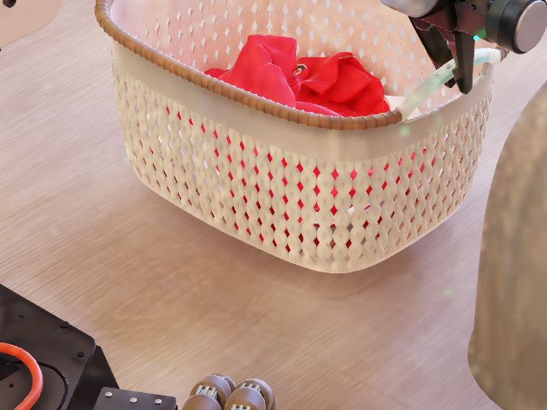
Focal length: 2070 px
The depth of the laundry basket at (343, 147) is 4.8 feet.
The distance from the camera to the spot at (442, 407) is 4.8 feet.
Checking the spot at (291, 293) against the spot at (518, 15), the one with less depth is the spot at (518, 15).
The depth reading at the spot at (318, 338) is 5.0 feet.
